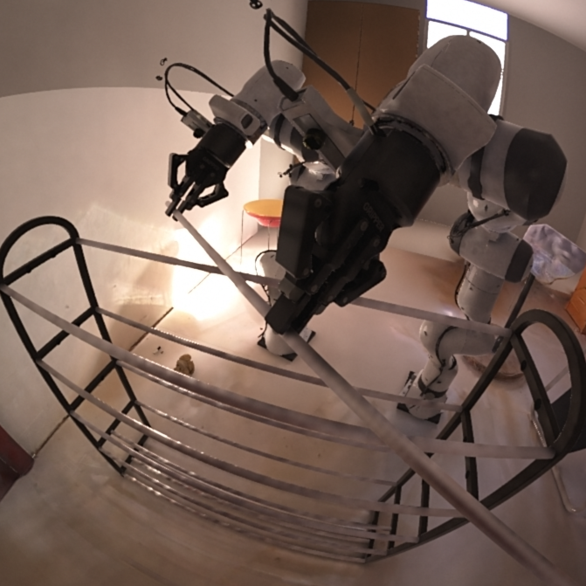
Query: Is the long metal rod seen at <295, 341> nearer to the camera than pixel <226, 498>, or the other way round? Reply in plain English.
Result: Of pixel <226, 498> and the long metal rod seen at <295, 341>, nearest the camera position is the long metal rod seen at <295, 341>.
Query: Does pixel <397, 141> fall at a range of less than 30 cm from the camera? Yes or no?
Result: Yes
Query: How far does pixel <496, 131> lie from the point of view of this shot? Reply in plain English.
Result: The distance between the camera and pixel <496, 131> comes out to 21.0 cm.
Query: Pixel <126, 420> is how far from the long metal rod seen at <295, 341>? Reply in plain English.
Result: Taking depth into account, the long metal rod seen at <295, 341> and pixel <126, 420> are 28.9 cm apart.
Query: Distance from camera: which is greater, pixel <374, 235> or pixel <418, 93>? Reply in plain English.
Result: Checking pixel <374, 235> against pixel <418, 93>, the farther from the camera turns out to be pixel <374, 235>.
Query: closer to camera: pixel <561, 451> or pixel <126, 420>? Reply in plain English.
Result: Between pixel <561, 451> and pixel <126, 420>, the one more in the foreground is pixel <561, 451>.
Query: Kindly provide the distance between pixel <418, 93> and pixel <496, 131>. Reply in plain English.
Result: The Euclidean distance from pixel <418, 93> to pixel <496, 131> measures 14.7 cm.
